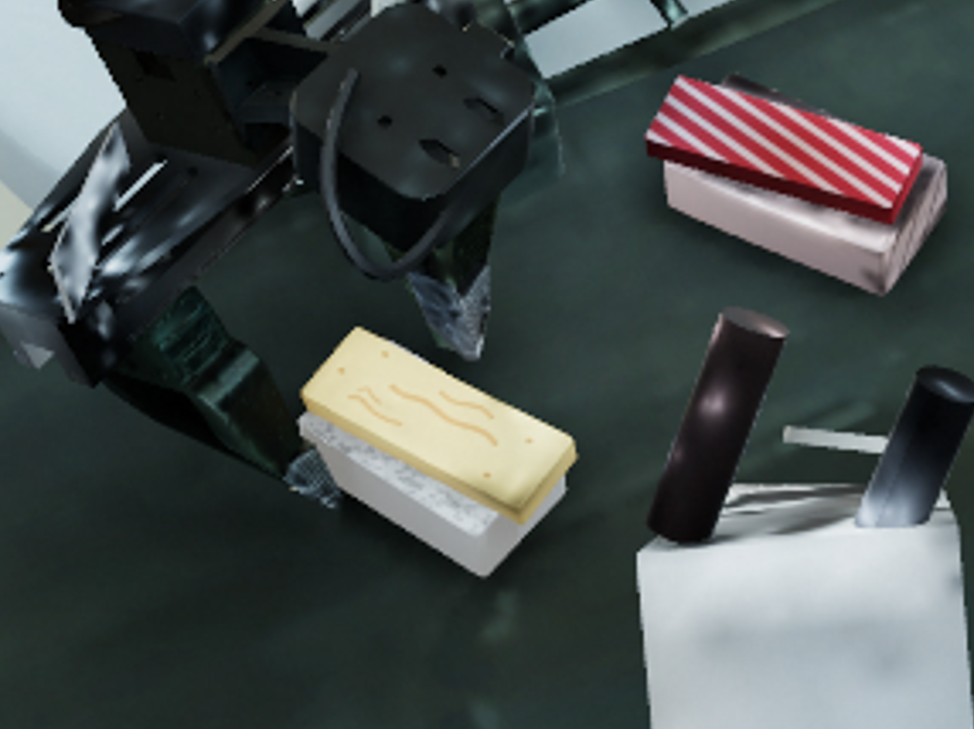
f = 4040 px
> How long does the striped block measure from end to end? Round it.
8 cm
> Judging by the image, how wide do you think the striped block is? Round it.
4 cm
> The knife handle at 672,512: how long? Round it.
6 cm
